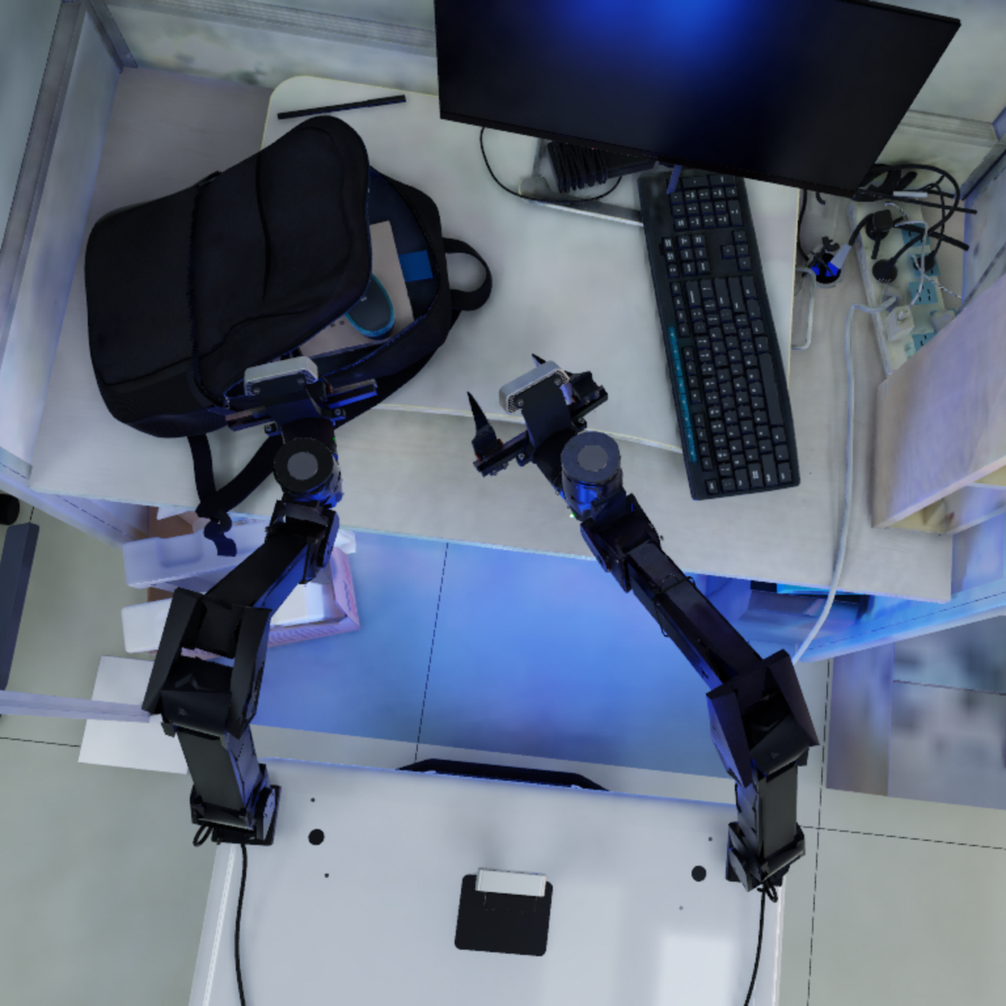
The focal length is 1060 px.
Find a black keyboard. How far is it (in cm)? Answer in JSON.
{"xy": [725, 282], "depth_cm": 140.3}
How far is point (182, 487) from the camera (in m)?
1.35
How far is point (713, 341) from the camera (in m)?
1.39
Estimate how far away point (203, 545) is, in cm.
158.6
